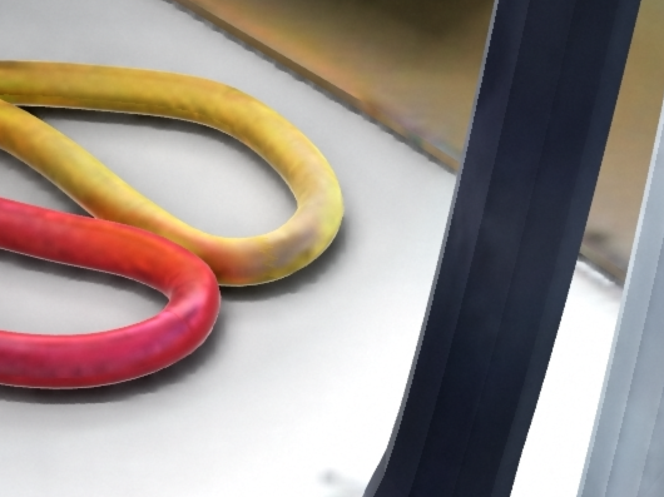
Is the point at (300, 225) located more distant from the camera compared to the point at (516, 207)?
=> yes
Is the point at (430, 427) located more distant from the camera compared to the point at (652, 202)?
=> yes
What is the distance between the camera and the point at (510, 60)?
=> 0.335m
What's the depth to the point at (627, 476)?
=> 0.309m
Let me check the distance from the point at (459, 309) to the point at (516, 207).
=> 0.017m
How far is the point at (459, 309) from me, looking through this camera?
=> 0.353m
